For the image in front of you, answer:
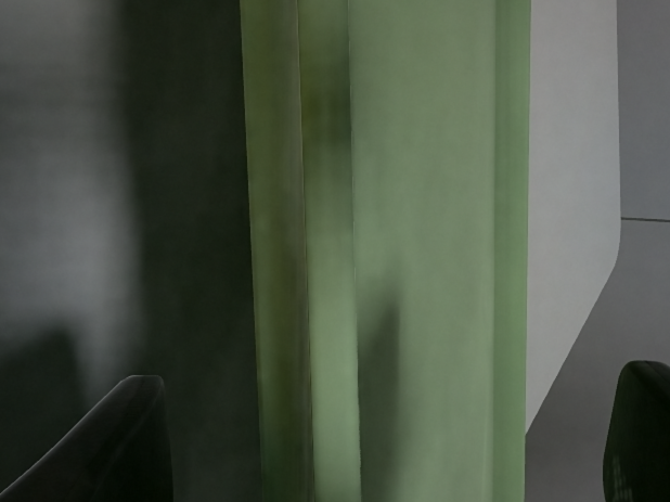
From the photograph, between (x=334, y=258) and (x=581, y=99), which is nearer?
(x=334, y=258)

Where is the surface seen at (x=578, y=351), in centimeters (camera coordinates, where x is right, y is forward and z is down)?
(19.3, 67.9, 8.0)

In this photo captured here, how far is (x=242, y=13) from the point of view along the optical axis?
0.098m

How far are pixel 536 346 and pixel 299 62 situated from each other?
13.52 inches

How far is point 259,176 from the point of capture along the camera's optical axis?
10.1cm

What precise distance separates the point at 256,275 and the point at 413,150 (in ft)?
0.289

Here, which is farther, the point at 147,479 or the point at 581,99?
the point at 581,99

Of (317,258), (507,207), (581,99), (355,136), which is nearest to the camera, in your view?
(317,258)

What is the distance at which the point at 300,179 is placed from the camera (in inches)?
3.78

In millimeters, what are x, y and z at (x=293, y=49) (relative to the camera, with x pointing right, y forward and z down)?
(-5, 93, -22)

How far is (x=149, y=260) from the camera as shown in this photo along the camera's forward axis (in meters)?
0.172

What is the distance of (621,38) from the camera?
0.533m

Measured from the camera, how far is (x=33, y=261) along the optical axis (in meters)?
0.147

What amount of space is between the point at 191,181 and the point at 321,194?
0.095 metres

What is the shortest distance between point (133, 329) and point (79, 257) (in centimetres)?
2.1

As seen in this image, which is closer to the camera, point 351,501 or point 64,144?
point 351,501

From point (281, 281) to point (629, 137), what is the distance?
50.4 cm

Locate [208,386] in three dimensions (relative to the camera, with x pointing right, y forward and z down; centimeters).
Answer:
(-2.8, 19.2, 3.0)

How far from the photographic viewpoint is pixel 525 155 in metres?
0.338

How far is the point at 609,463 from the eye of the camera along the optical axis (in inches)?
4.67

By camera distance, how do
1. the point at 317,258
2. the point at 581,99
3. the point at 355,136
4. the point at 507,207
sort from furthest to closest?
the point at 581,99
the point at 507,207
the point at 355,136
the point at 317,258

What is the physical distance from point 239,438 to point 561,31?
0.286 metres

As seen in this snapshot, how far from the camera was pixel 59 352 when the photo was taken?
0.154 metres
